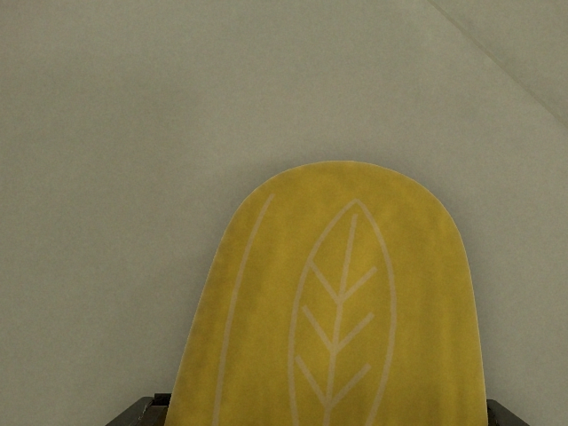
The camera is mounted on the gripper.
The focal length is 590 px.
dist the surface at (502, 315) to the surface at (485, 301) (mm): 4
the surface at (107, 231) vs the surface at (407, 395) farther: surface at (107, 231)
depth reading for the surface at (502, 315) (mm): 117
